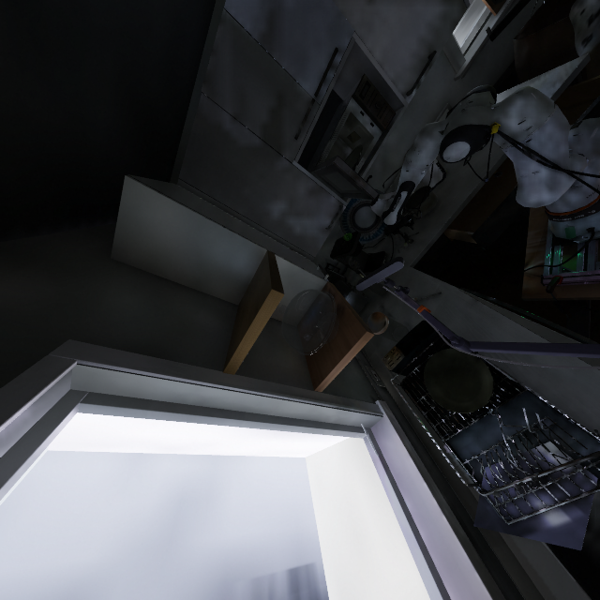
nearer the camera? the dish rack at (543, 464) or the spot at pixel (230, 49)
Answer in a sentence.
The dish rack at (543, 464) is in front.
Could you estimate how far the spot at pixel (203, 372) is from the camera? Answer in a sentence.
The camera is 511 mm from the spot at pixel (203, 372).
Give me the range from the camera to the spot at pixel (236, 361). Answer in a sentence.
I'd say 530 mm.
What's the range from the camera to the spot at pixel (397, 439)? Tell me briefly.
Approximately 711 mm.
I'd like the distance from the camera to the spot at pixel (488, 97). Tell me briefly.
Estimated at 528 mm.
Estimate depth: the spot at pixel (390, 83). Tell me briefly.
Close to 923 mm.
